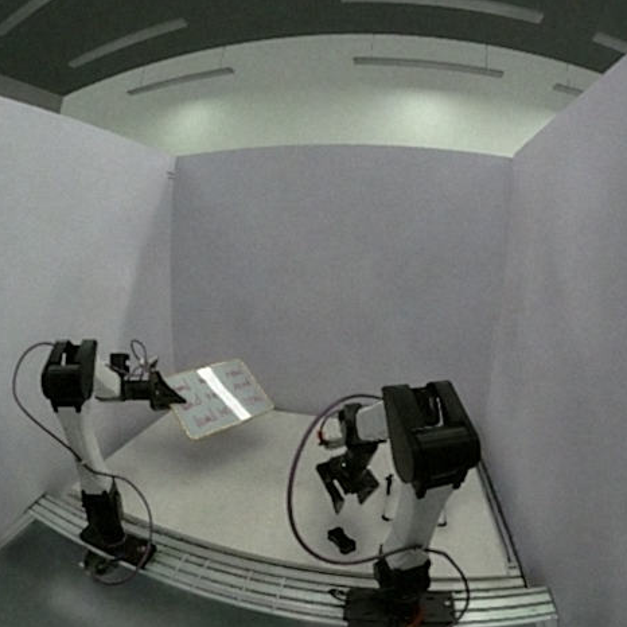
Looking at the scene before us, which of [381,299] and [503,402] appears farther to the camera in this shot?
[381,299]

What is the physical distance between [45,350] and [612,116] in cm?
136.0

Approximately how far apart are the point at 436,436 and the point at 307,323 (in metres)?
0.938

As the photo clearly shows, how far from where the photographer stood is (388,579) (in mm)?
449

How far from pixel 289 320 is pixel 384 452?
0.565 m

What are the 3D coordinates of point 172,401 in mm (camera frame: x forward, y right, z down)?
(901, -384, 227)

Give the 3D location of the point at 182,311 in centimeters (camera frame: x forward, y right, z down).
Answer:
(141.4, -54.0, -1.2)

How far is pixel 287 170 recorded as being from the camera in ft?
3.981

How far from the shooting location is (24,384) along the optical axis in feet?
2.354

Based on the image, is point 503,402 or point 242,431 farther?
point 242,431

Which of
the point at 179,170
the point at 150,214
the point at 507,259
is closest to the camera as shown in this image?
the point at 507,259

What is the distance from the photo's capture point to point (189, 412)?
91.6cm

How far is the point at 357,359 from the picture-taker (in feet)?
4.141

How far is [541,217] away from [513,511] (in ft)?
2.582

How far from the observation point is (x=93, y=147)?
87.8cm

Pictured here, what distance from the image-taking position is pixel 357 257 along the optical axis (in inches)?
47.37

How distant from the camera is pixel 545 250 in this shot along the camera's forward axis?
2.405ft
